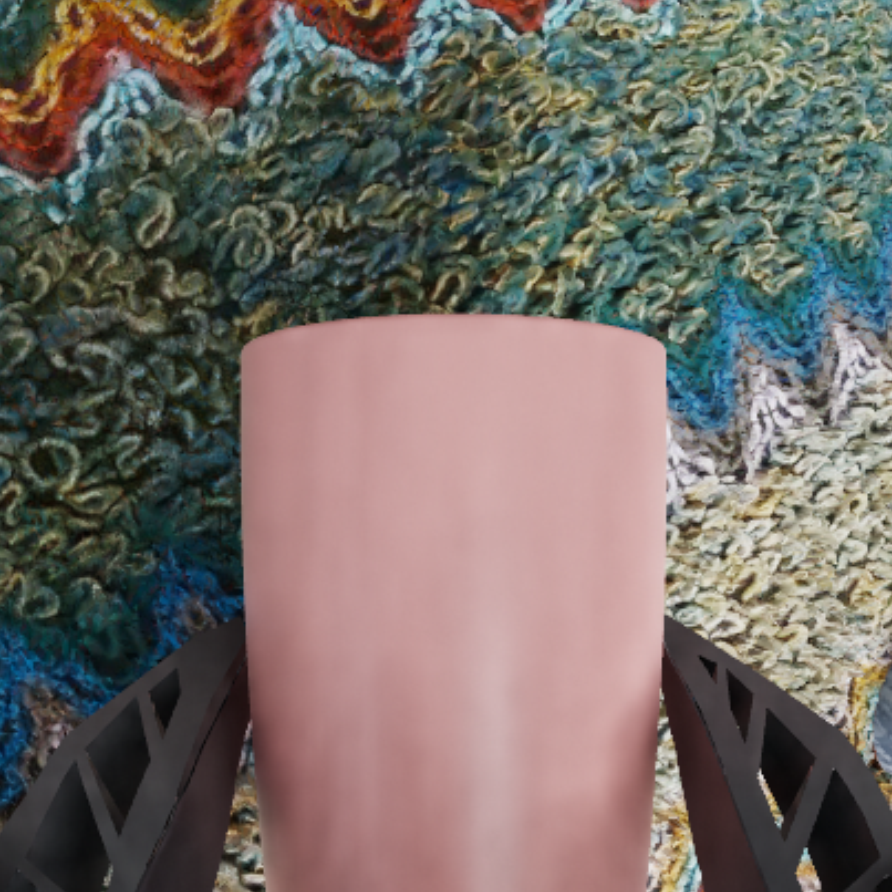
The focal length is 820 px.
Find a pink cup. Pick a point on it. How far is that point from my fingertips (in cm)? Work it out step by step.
Where the fingertips would meet: pixel (453, 640), depth ≈ 14.0 cm
Pink cup: pixel (448, 711), depth ≈ 9.9 cm
Ahead = object depth − fingertip depth = 9.9 − 14.0 = -4.1 cm
Right of the fingertips ≈ 0.0 cm
Down from the fingertips ≈ 0.4 cm
Distance = √(ahead² + right² + down²) = √((-4.1)² + 0.0² + 0.4²) = 4.1 cm
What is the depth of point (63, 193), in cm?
15.2
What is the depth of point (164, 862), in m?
0.09
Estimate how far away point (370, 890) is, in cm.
10.4
